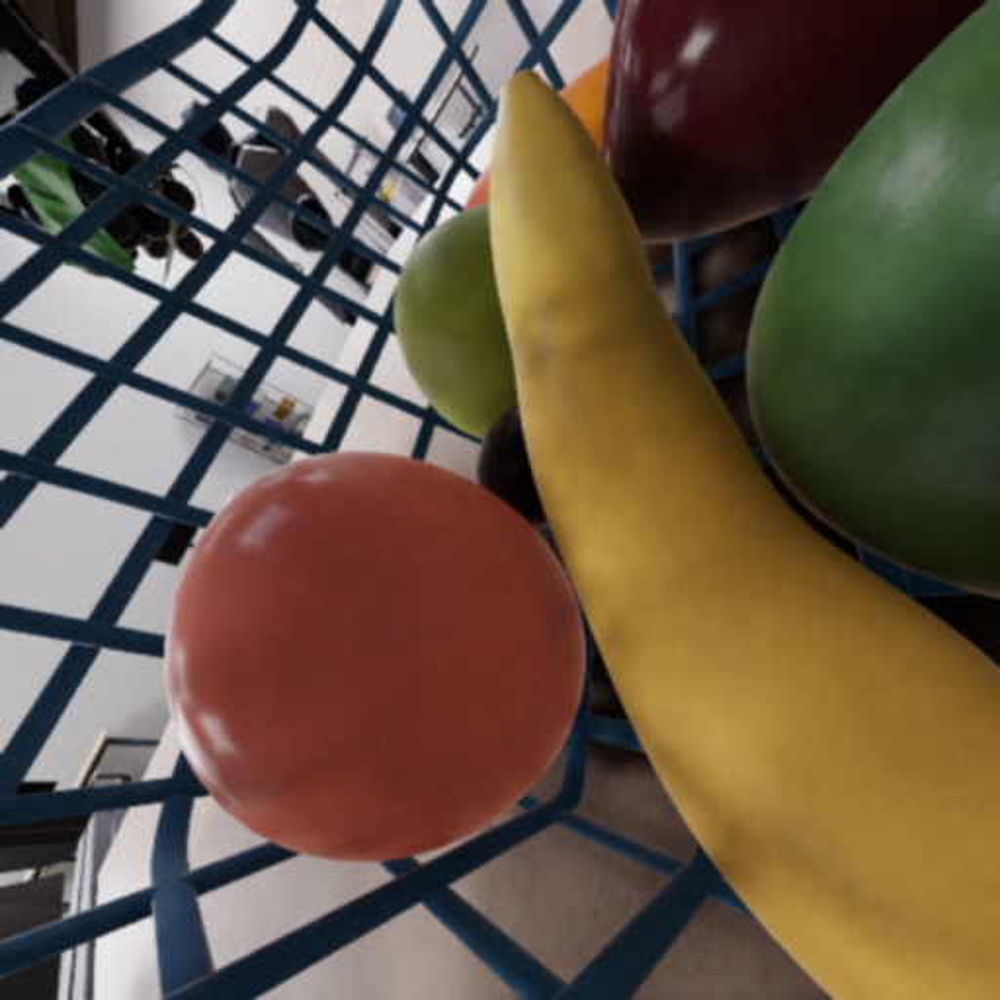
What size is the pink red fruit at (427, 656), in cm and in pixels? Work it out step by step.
Real size ~ 7.0 cm
Edges: (164, 656), (585, 656)
Size in the image = 585 - 164 = 421 px
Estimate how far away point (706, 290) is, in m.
0.13
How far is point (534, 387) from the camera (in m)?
0.07
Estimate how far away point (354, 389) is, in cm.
13.5
